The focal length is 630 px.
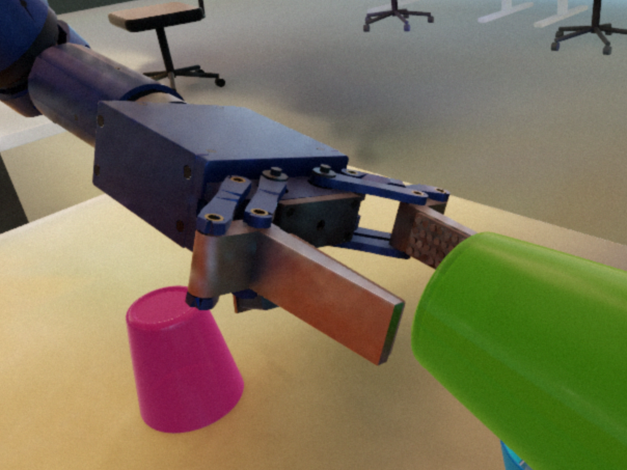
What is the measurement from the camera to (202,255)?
20.5cm

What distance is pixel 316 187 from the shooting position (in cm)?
27.4

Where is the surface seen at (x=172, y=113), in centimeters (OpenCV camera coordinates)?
(-6.3, -5.6, 30.1)

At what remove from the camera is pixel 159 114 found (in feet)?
0.965

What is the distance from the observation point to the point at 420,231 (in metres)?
0.272

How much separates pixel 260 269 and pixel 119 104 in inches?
4.92

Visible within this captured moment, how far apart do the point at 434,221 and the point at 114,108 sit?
0.147 m

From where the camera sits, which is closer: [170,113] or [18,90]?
[170,113]

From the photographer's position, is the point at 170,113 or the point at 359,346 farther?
the point at 170,113

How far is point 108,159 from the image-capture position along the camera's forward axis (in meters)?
0.295

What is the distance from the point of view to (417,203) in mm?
279

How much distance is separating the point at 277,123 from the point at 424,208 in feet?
0.314

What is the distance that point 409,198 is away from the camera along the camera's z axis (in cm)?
27.8

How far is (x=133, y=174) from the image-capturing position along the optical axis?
28.2cm

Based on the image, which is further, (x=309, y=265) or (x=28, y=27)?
(x=28, y=27)

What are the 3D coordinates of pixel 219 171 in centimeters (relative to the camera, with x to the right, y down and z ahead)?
(-3.6, -2.4, 25.1)

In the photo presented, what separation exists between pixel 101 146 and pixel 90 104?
0.049 m
